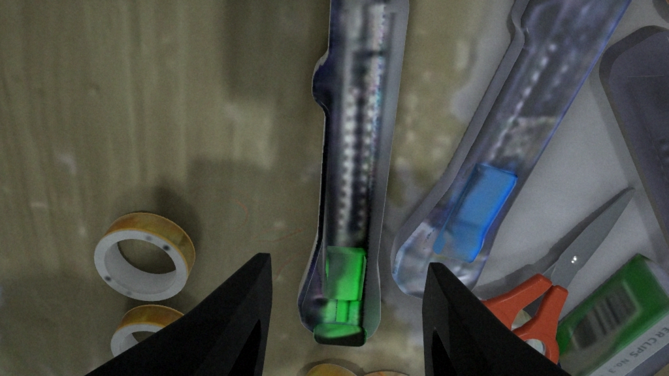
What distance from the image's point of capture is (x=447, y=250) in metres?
0.176

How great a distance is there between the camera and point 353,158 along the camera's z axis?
0.545ft

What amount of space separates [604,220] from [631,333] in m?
0.041

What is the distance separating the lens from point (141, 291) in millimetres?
202

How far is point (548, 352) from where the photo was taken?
0.201 meters

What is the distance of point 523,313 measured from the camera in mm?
209

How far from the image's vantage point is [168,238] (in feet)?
0.618

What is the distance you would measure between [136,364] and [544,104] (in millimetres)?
133

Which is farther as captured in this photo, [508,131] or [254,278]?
[508,131]

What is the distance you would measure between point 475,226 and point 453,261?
0.74 inches

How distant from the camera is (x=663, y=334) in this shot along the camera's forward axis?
0.580ft

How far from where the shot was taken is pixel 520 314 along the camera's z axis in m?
0.207

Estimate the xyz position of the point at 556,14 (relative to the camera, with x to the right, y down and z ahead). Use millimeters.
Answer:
(60, -47, 139)

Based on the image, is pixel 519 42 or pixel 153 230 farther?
pixel 153 230

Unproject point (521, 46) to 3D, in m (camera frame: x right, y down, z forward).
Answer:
(0.053, -0.040, 0.146)

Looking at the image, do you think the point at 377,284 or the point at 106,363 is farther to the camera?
the point at 377,284

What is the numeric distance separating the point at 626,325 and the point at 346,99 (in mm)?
130
